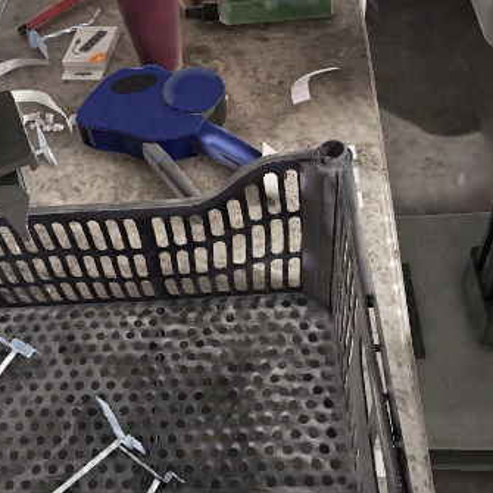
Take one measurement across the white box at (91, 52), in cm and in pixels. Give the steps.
Real size ~ 6.3 cm
Opposite edges: (66, 52), (111, 52)
Size in the image = 111 - 66 = 45 px
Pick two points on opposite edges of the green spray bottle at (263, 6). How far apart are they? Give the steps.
Real size ~ 14.9 cm
Opposite edges: (219, 10), (332, 0)
Size in the image = sqrt((332 - 219)**2 + (10 - 0)**2) = 113 px
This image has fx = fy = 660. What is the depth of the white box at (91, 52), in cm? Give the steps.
Distance from the camera = focal length * real size / size in the image = 660 * 6.3 / 45 = 92.4 cm
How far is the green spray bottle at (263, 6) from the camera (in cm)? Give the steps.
Distance from the camera = focal length * real size / size in the image = 660 * 14.9 / 113 = 87.0 cm
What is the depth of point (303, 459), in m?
0.532
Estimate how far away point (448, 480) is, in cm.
119.8
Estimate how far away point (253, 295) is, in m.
0.634
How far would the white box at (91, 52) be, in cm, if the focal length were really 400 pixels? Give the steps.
Distance from the camera = focal length * real size / size in the image = 400 * 6.3 / 45 = 56.0 cm
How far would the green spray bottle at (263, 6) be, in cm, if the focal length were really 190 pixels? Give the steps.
Distance from the camera = focal length * real size / size in the image = 190 * 14.9 / 113 = 25.1 cm
